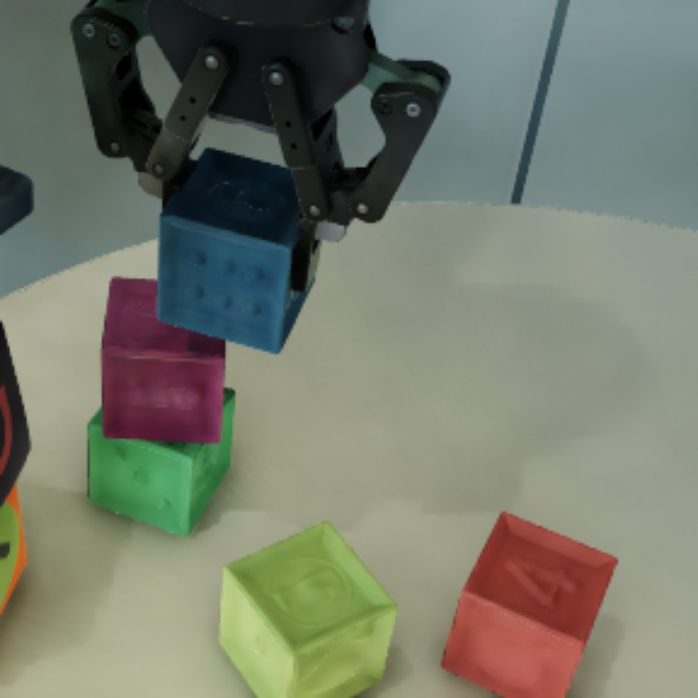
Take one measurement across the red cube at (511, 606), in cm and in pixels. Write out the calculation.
Actual span ≈ 5.5 cm
Edges: (463, 587), (588, 638)
Apparent span = √((588 - 463)² + (638 - 587)²) = 135 px
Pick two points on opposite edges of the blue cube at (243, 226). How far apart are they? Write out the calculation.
Actual span ≈ 7.6 cm
Edges: (214, 336), (261, 160)
Apparent span = √((261 - 214)² + (336 - 160)²) = 182 px
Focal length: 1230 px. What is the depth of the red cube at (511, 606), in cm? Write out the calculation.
Distance = focal length × actual span / apparent span = 1230 × 5.5 / 135 = 50.1 cm
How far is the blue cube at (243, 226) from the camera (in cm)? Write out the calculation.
Distance = focal length × actual span / apparent span = 1230 × 7.6 / 182 = 51.4 cm
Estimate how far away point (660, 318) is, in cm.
76.6
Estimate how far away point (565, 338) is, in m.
0.745
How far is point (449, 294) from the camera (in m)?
0.769
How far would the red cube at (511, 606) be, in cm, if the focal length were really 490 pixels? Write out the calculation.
Distance = focal length × actual span / apparent span = 490 × 5.5 / 135 = 20.0 cm
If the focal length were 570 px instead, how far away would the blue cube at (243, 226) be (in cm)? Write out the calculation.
Distance = focal length × actual span / apparent span = 570 × 7.6 / 182 = 23.8 cm
